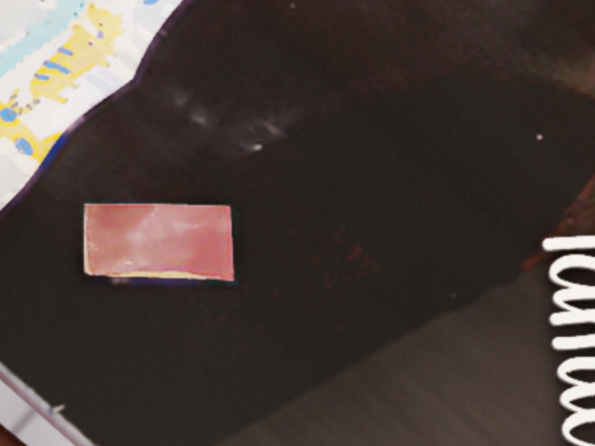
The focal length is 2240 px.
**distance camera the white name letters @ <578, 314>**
The depth is 0.986 m.

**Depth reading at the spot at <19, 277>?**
Around 0.974 m.

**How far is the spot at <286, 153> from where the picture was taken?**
About 0.998 m from the camera.

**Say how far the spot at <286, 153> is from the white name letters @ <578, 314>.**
Somewhere around 0.148 m.

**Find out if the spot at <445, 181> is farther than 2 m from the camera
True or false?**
False

